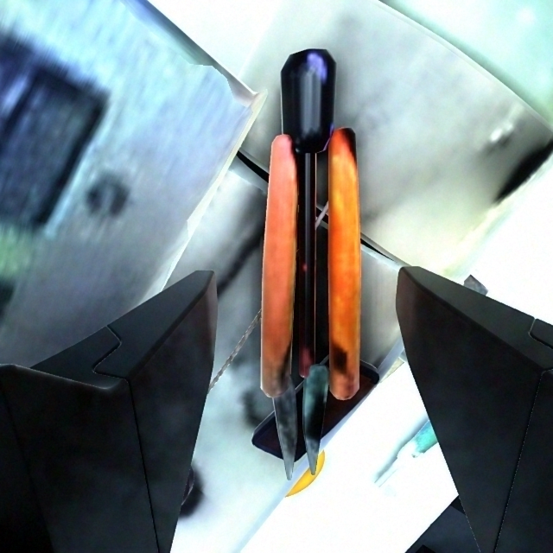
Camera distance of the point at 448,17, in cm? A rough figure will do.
Somewhere near 13 cm.
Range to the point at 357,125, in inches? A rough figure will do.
About 5 in from the camera.
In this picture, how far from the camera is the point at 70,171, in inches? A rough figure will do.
Close to 4 in.
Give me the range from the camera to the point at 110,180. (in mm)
Approximately 100 mm.
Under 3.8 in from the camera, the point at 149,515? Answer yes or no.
Yes
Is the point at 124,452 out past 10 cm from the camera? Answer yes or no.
No
